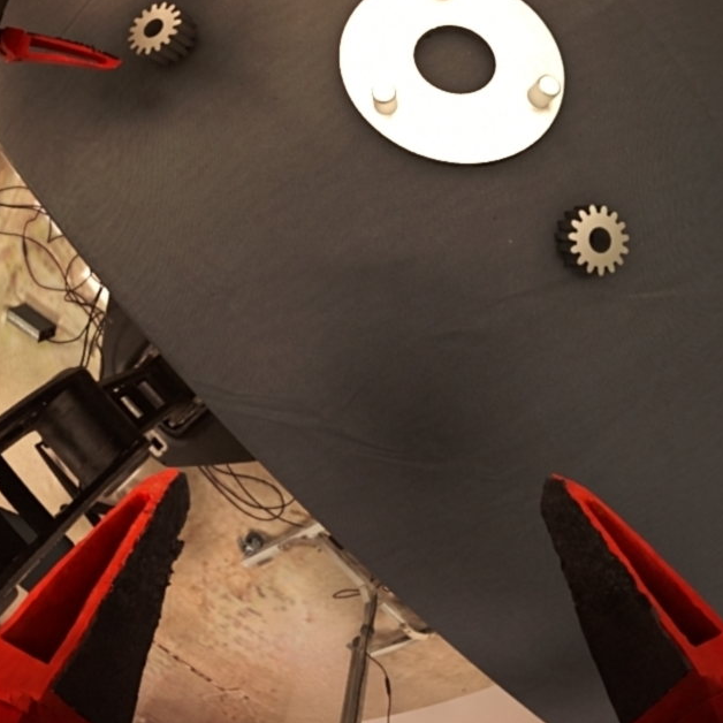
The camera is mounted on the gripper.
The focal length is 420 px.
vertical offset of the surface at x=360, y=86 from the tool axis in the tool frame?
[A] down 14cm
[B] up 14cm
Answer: [B]
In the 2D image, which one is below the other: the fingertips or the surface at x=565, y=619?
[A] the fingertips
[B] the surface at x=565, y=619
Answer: [B]
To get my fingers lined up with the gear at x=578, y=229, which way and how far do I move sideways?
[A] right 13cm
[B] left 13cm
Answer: [A]
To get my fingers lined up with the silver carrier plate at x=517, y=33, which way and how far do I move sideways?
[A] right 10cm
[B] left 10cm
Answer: [A]
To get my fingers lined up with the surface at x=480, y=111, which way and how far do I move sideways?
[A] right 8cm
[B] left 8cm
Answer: [A]
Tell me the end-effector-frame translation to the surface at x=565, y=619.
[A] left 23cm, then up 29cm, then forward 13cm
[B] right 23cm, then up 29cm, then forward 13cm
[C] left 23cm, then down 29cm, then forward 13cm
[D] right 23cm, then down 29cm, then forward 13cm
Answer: [D]
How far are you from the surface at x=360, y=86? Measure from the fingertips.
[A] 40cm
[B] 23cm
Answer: [B]
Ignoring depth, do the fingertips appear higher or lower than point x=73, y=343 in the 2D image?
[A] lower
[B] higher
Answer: [A]
